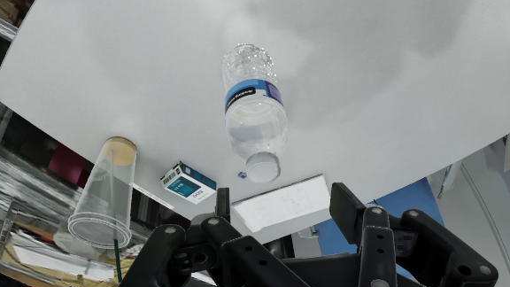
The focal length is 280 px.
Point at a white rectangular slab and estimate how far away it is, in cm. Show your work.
Location: (303, 203)
Endpoints: (239, 218), (327, 189)
Apparent size = sqrt((327 - 239)**2 + (218 - 189)**2) = 93 px
Real size ~ 21.5 cm
Distance from the camera = focal length * real size / apparent size = 280 * 21.5 / 93 = 64.7 cm
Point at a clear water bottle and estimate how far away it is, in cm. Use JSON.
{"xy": [252, 94], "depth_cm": 25.5}
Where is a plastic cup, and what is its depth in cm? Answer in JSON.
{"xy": [118, 182], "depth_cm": 39.3}
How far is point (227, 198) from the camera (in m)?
0.14
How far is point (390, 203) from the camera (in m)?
0.86
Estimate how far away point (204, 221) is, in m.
0.12
